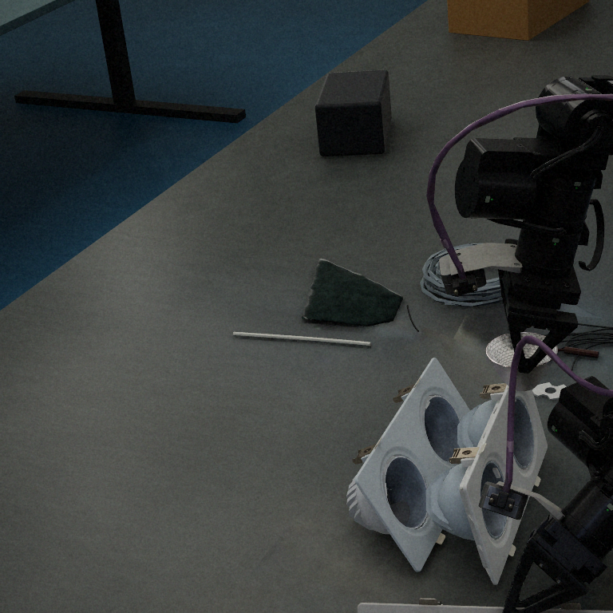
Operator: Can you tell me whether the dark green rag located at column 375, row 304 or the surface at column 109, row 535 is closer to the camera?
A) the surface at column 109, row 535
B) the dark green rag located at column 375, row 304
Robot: A)
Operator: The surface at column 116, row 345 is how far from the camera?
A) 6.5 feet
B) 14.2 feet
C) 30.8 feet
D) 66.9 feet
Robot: A)
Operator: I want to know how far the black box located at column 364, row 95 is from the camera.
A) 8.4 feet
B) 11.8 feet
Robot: A)
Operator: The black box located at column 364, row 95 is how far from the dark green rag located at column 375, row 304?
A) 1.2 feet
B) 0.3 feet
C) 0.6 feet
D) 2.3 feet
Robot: D)
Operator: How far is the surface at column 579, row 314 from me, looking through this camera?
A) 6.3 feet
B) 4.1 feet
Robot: A)
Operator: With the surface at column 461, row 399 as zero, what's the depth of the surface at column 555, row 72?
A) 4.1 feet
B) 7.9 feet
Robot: A)
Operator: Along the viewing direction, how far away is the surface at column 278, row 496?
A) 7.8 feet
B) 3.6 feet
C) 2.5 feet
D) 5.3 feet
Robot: D)
